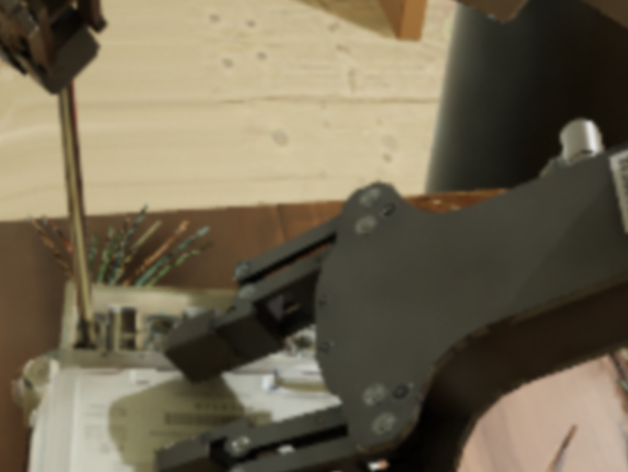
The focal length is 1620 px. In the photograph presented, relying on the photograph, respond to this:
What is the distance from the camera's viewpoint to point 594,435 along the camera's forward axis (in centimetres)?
53.9

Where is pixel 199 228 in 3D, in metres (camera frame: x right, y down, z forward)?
(-0.042, -0.003, 0.588)

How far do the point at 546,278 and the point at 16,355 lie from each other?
0.21 meters

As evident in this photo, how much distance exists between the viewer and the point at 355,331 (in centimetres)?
41.8

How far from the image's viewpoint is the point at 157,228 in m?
0.59

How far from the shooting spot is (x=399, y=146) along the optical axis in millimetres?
2037

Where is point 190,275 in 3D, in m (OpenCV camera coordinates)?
(-0.044, 0.014, 0.571)

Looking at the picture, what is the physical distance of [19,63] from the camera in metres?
0.41

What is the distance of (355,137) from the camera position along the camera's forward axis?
80.44 inches

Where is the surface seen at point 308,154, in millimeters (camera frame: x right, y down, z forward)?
(-8, -100, 2001)

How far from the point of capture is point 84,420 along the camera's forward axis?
1.509ft

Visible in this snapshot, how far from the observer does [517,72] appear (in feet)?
2.42

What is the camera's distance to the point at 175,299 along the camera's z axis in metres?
0.51
